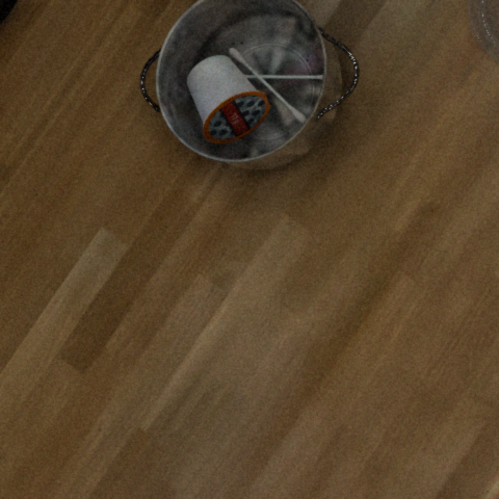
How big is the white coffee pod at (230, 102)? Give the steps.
True size ≈ 5.9 cm
Edges: (215, 55), (242, 137)
Apparent size = sqrt((242 - 215)^2 + (137 - 55)^2) = 86 px
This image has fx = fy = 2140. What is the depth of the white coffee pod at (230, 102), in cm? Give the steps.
Distance from the camera = focal length * true size / apparent size = 2140 * 5.9 / 86 = 146.8 cm
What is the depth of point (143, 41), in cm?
151.3
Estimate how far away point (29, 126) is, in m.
1.535
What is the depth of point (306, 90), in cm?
146.1
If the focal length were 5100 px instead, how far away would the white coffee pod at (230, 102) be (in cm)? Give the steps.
Distance from the camera = focal length * true size / apparent size = 5100 * 5.9 / 86 = 349.9 cm
